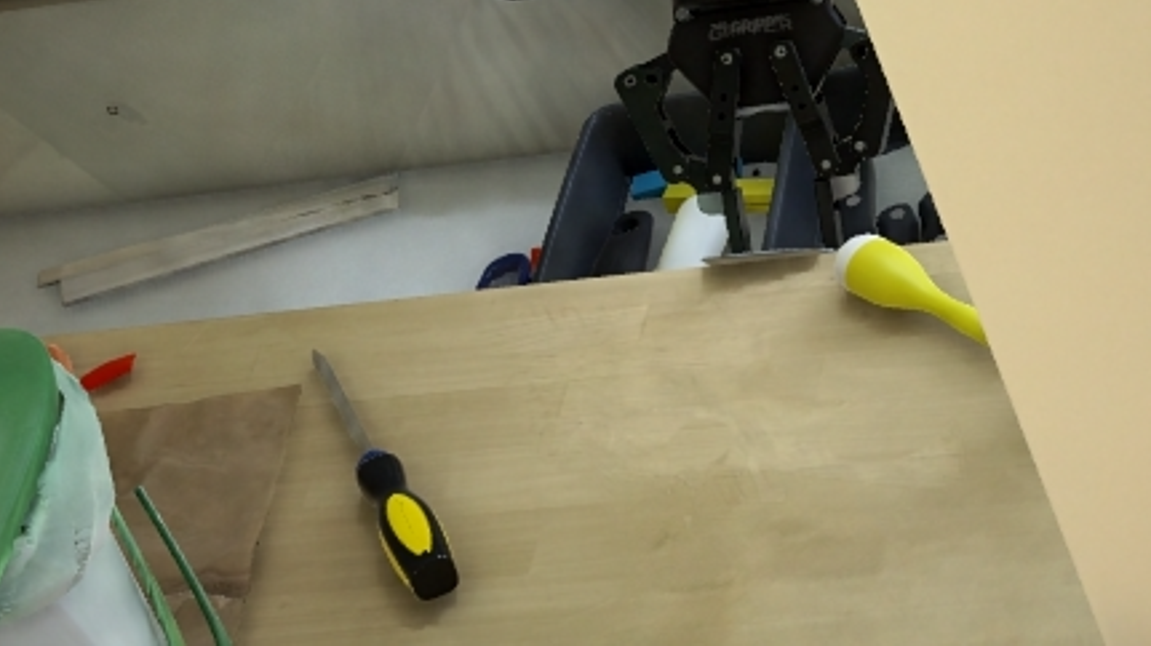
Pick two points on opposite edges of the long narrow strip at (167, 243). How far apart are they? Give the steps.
Actual size ≈ 20.3 cm
Opposite edges: (37, 280), (397, 180)
Size in pixels = sqrt((397 - 37)^2 + (280 - 180)^2) = 374 px
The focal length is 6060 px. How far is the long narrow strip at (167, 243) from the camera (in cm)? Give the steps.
Depth = focal length * actual size / size in pixels = 6060 * 20.3 / 374 = 328.9 cm
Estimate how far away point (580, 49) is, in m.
3.128
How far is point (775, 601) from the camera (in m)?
2.584
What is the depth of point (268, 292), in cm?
317.1
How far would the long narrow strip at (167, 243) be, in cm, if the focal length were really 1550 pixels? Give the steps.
Depth = focal length * actual size / size in pixels = 1550 * 20.3 / 374 = 84.1 cm
